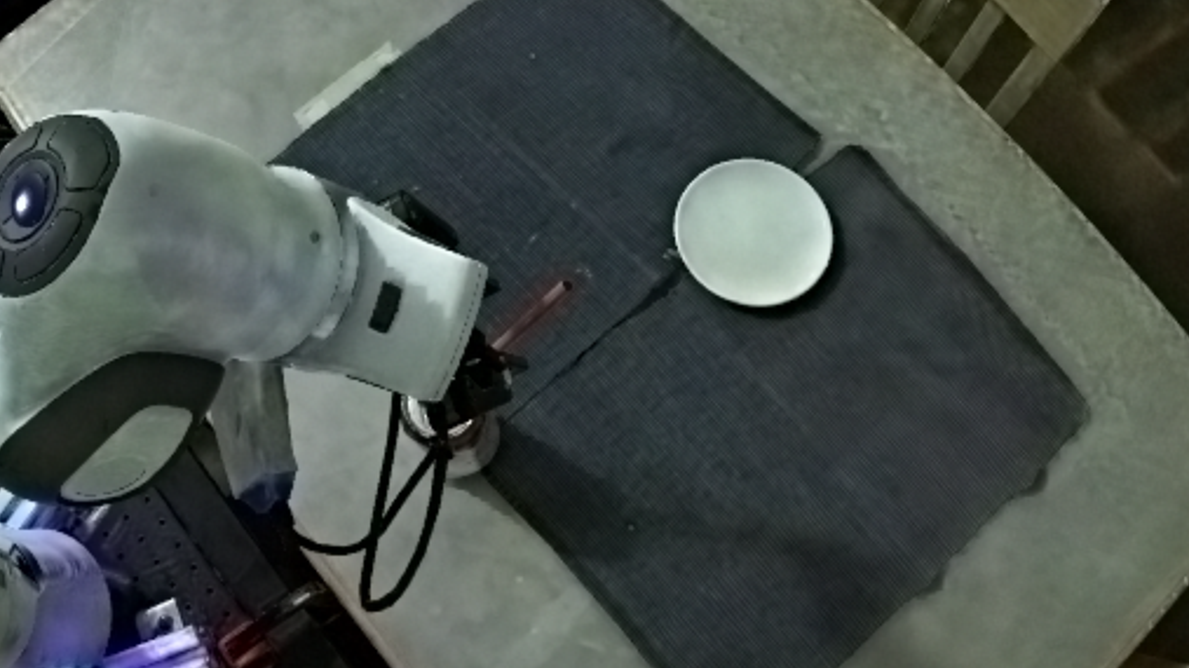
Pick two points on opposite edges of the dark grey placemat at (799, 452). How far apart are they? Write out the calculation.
Physical span ≈ 32.7 cm
Edges: (666, 298), (920, 592)
Apparent span = √((920 − 666)² + (592 − 298)²) = 389 px
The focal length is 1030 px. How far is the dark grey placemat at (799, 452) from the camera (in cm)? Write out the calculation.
Distance = focal length × physical span ÷ apparent span = 1030 × 32.7 ÷ 389 = 86.6 cm
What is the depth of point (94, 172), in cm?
32.5
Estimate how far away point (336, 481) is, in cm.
85.0
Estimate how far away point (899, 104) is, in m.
0.896
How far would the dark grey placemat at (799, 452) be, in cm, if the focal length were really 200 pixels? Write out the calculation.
Distance = focal length × physical span ÷ apparent span = 200 × 32.7 ÷ 389 = 16.8 cm
